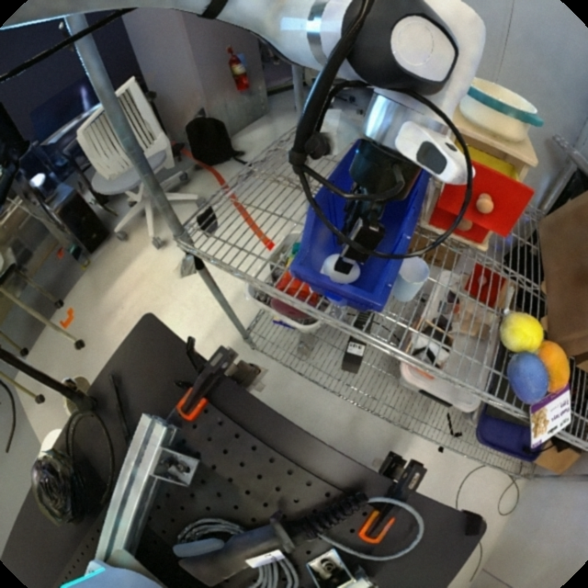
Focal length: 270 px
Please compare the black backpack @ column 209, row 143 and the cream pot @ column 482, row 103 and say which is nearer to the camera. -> Should be the cream pot.
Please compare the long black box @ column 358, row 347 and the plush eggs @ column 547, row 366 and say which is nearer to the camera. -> Should be the plush eggs.
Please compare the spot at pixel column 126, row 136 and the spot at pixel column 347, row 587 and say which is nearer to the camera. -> Should be the spot at pixel column 347, row 587.
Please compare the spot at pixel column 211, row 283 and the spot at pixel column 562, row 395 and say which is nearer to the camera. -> Should be the spot at pixel column 562, row 395.
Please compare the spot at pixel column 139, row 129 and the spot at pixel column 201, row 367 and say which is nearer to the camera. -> Should be the spot at pixel column 201, row 367.
